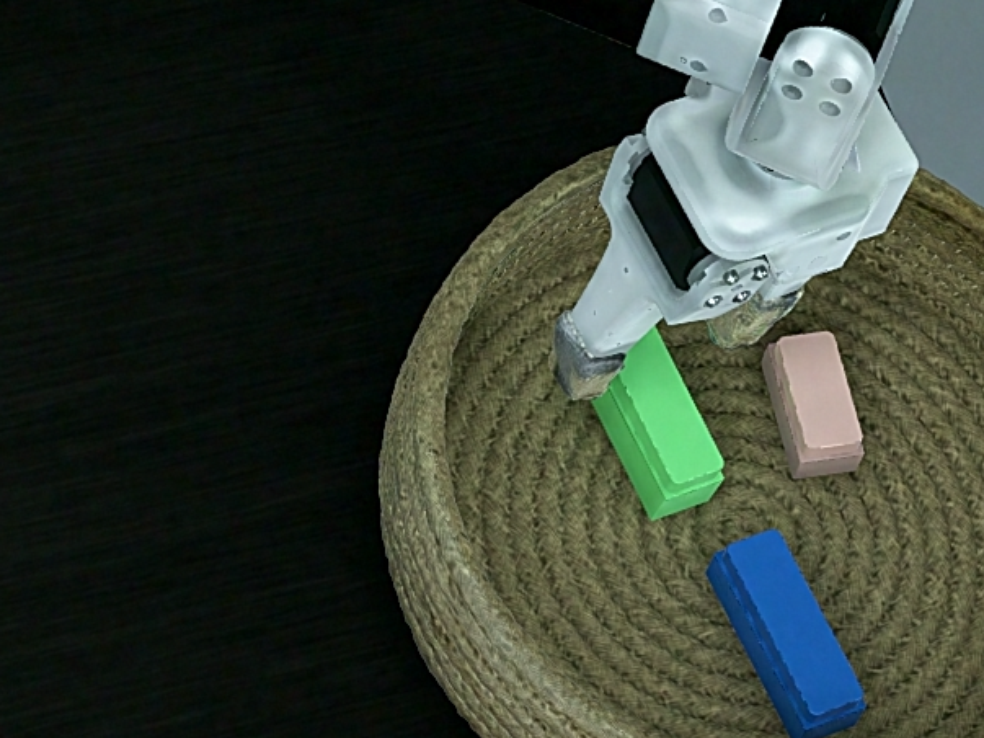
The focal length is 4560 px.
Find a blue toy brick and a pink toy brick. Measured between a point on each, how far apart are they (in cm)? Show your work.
Blue toy brick: pixel (762, 626), depth ≈ 122.7 cm
Pink toy brick: pixel (818, 399), depth ≈ 126.6 cm
Gap across the image ≈ 6.3 cm
Depth gap = 126.6 - 122.7 = 3.9 cm
Total distance = √(gap across the image² + depth gap²) = √(6.3² + 3.9²) = 7.4 cm
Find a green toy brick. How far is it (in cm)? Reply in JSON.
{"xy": [681, 479], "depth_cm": 123.7}
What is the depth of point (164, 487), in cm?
122.8
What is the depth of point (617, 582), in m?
1.242
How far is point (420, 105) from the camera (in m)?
1.308
